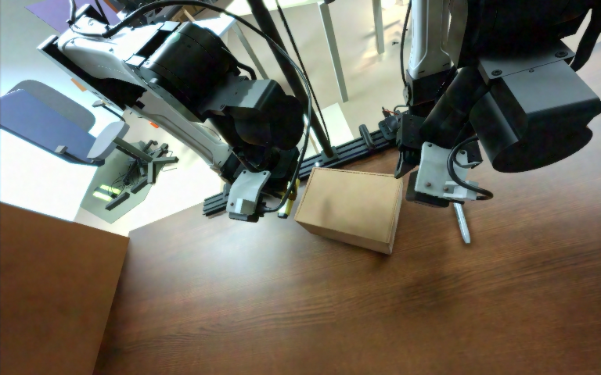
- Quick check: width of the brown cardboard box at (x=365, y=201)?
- roughly 7.9 inches
